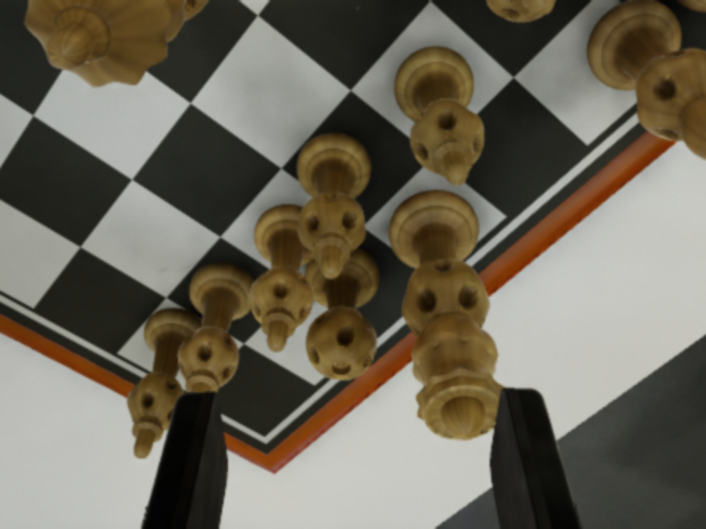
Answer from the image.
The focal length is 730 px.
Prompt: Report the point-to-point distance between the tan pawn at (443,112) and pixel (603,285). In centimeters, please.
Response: 14.8cm

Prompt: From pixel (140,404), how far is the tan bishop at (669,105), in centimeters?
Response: 20.3cm

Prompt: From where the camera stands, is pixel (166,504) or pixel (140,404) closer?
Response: pixel (166,504)

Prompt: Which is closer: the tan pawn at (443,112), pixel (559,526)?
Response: pixel (559,526)

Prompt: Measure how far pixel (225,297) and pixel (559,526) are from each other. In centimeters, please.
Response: 20.6cm

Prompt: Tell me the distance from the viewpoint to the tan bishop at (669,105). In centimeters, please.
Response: 19.7cm

